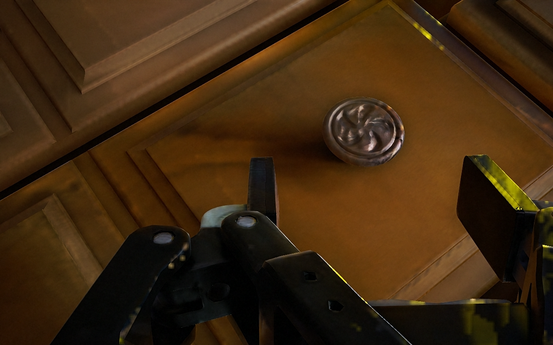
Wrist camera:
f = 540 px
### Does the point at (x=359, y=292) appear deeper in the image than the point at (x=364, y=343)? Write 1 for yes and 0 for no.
1

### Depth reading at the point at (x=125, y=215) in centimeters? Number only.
22.1

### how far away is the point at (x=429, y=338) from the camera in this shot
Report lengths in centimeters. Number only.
9.3

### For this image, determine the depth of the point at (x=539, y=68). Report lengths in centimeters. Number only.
24.7

